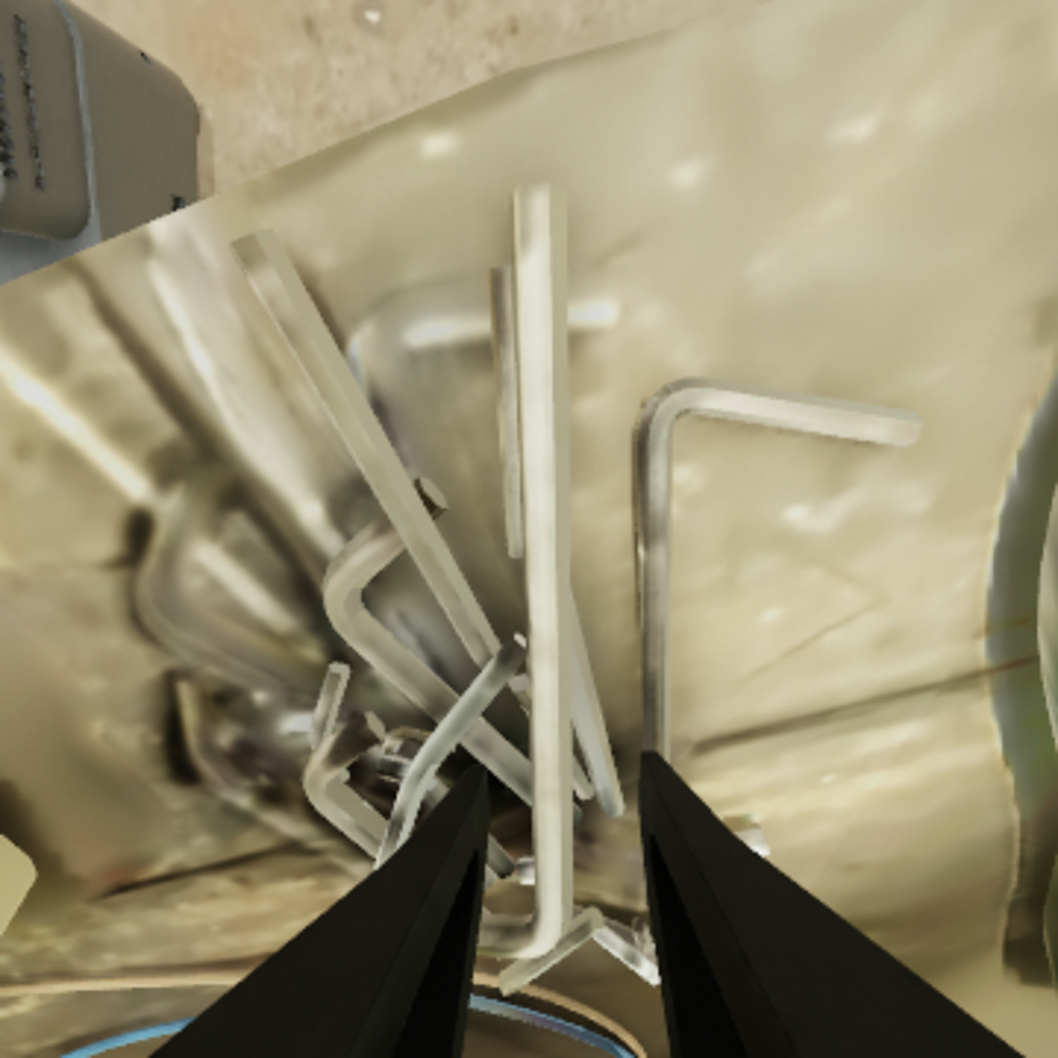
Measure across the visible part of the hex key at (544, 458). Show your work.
Real span ≈ 16.9 cm
Opposite edges: (523, 957), (556, 188)
Span in pixels = √((556 - 523)² + (957 - 188)²) = 770 px
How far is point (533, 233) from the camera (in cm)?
8.9
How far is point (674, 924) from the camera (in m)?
0.089
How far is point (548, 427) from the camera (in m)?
0.099
